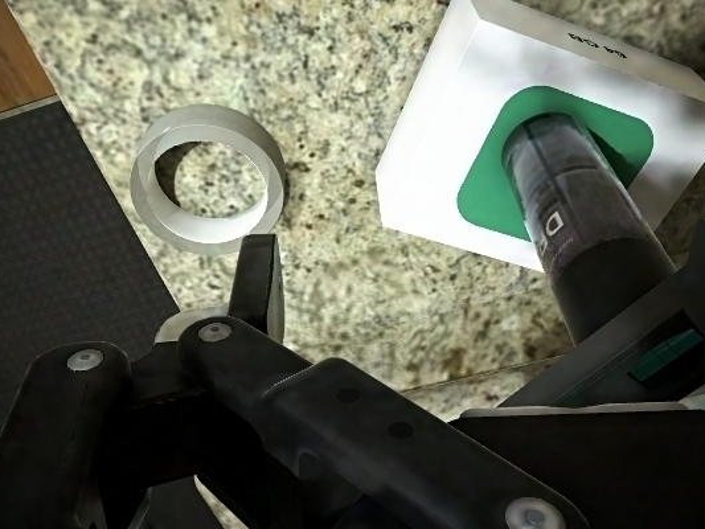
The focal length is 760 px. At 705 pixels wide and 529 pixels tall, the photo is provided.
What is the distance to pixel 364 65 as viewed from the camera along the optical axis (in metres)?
0.47

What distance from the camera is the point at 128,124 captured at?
49.1cm

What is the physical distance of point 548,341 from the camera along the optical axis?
1.776 ft

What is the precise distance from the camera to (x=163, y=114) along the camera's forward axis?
488 millimetres

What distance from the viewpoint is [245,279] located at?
0.13 metres

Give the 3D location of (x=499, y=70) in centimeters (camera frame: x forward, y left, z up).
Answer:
(40.8, -7.9, 10.4)

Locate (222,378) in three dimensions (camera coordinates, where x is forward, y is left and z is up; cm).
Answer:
(10.3, 1.8, -1.6)

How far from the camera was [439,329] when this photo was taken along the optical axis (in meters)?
0.58

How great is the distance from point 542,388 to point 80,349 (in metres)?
0.22

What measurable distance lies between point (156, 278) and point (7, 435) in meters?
1.58

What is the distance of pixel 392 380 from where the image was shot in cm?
55.7

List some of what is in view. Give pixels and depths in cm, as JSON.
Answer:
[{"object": "tape roll", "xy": [222, 230], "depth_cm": 52.2}, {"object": "bottle", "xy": [546, 192], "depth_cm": 36.8}]

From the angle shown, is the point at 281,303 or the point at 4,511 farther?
the point at 281,303

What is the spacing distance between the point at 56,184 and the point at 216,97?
1.12 m

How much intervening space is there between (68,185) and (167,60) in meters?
1.11

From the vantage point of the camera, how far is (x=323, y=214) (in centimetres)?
53.9

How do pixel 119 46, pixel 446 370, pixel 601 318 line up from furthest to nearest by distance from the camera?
1. pixel 446 370
2. pixel 119 46
3. pixel 601 318

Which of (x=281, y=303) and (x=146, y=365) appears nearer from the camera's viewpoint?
(x=146, y=365)
